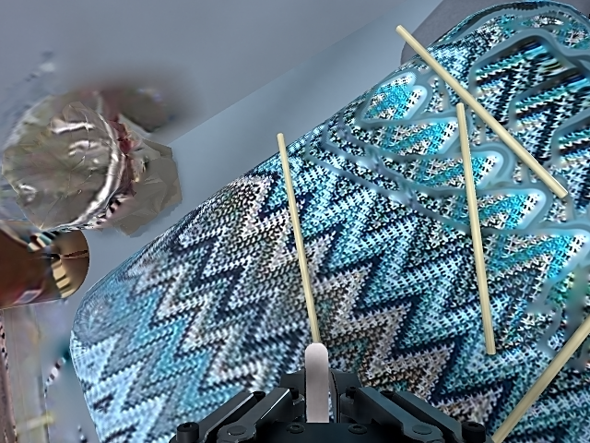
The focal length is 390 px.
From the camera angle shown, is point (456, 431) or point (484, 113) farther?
point (484, 113)

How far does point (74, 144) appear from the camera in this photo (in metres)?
0.77

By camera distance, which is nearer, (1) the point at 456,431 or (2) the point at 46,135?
(1) the point at 456,431

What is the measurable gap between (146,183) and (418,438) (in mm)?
810

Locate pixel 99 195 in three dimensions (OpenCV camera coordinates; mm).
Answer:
(-362, -49, 724)

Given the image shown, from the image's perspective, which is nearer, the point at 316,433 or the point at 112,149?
the point at 316,433

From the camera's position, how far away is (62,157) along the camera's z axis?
2.535ft

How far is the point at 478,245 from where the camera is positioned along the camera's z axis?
0.983 ft

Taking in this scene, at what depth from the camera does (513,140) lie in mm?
303

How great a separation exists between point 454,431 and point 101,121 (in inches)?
31.78

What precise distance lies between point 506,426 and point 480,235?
0.446 ft

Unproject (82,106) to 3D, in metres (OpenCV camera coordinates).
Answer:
(-0.405, -0.219, 0.746)

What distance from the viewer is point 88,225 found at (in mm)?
768

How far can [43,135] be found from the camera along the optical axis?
777 millimetres

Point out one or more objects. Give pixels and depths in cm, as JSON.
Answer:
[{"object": "container", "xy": [59, 185], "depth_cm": 77.7}, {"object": "wooden chopstick", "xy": [534, 389], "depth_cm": 27.4}]

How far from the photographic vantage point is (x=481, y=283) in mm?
295

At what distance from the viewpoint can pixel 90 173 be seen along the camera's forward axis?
29.66 inches

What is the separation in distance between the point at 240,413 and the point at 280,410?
1.4 centimetres
